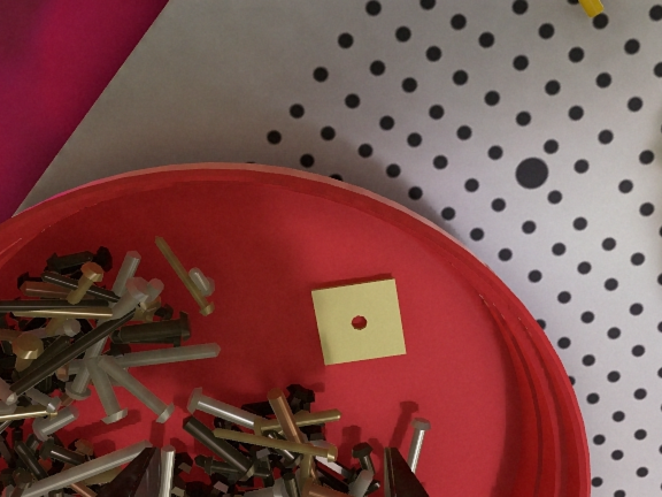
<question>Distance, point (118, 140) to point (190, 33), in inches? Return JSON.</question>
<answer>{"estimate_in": 1.0}</answer>
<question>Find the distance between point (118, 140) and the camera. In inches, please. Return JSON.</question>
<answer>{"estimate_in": 7.4}</answer>
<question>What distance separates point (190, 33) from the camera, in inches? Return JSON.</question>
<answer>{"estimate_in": 7.1}</answer>
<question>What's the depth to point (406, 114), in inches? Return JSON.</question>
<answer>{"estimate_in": 7.3}</answer>
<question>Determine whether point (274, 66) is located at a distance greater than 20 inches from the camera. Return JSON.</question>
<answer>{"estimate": false}</answer>
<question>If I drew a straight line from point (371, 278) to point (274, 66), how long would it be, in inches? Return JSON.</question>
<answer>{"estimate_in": 1.7}</answer>
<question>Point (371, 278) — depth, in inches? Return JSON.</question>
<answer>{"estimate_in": 7.7}</answer>
